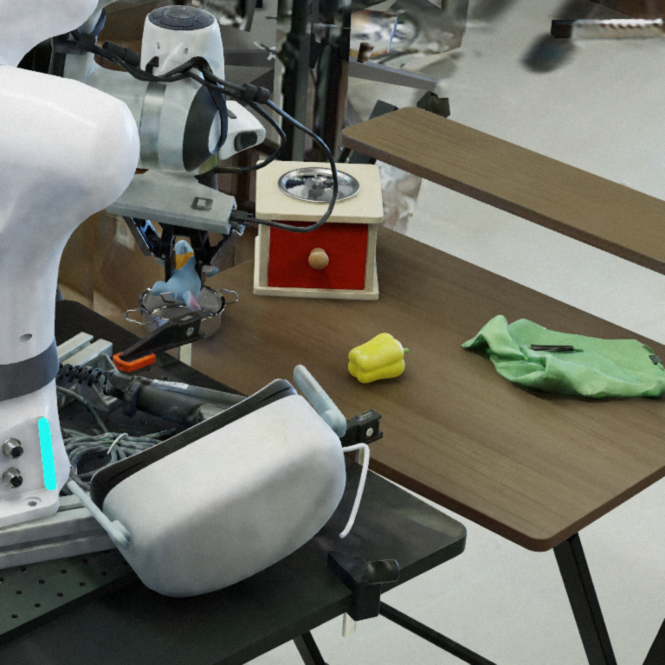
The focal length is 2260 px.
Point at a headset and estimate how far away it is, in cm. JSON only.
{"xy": [235, 501], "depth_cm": 191.0}
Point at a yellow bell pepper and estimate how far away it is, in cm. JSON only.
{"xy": [367, 360], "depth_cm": 248.7}
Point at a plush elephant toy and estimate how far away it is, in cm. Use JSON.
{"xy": [186, 290], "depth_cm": 253.4}
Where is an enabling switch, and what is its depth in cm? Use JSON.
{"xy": [138, 397], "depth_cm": 218.1}
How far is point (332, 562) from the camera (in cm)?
203.4
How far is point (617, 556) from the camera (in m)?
3.518
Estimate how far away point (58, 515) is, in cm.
199.7
